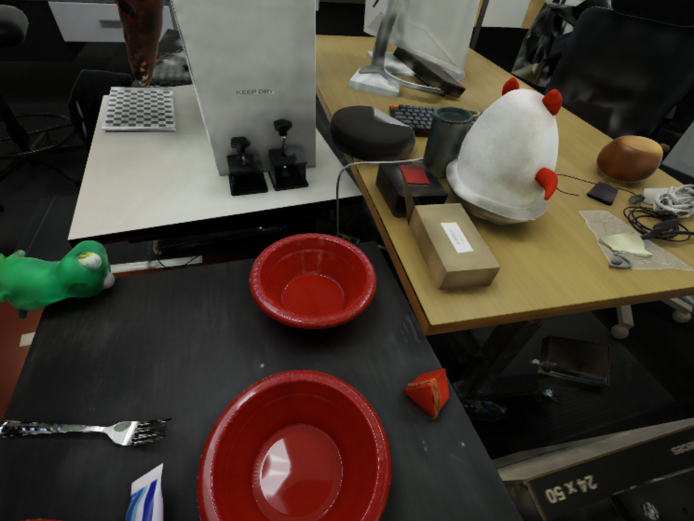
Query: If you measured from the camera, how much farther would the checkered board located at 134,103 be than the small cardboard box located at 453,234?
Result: 583 mm
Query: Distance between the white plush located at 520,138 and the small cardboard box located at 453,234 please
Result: 178 mm
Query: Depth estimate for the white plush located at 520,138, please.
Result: 536 mm
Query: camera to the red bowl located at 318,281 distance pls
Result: 543 mm
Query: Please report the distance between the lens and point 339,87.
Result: 1089 mm
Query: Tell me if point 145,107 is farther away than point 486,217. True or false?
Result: true
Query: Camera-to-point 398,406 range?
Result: 413 mm
